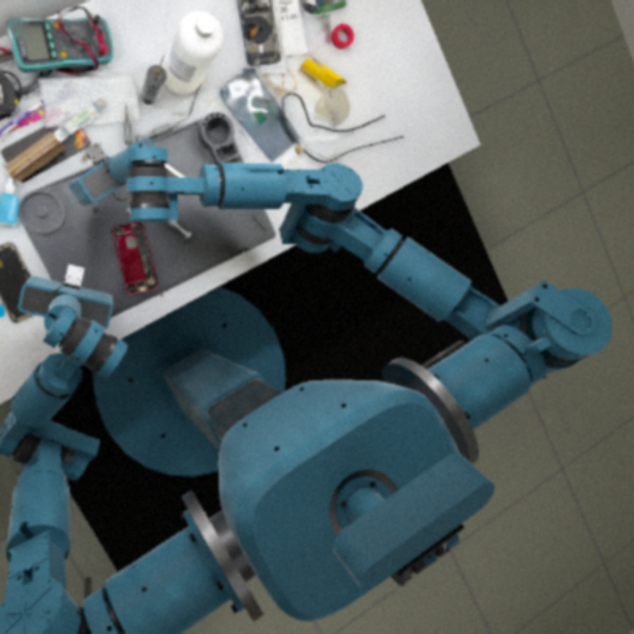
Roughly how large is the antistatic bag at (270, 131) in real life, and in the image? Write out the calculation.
Physical size ≈ 20.5 cm
Edges: (234, 77), (290, 161)
Size in pixels = √((290 - 234)² + (161 - 77)²) = 101 px
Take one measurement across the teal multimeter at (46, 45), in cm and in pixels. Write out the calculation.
Physical size ≈ 19.3 cm
Edges: (7, 52), (111, 34)
Size in pixels = √((111 - 7)² + (52 - 34)²) = 106 px
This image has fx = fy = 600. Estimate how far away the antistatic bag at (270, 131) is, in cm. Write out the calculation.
Distance = focal length × physical size / size in pixels = 600 × 20.5 / 101 = 121.8 cm
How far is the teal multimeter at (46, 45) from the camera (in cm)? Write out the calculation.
Distance = focal length × physical size / size in pixels = 600 × 19.3 / 106 = 109.2 cm
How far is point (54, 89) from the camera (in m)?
1.12
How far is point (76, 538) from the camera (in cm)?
192.5
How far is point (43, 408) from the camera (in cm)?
88.7
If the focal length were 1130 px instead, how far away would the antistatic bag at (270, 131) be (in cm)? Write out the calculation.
Distance = focal length × physical size / size in pixels = 1130 × 20.5 / 101 = 229.4 cm
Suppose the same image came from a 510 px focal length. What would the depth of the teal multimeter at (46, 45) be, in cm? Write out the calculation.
Distance = focal length × physical size / size in pixels = 510 × 19.3 / 106 = 92.9 cm
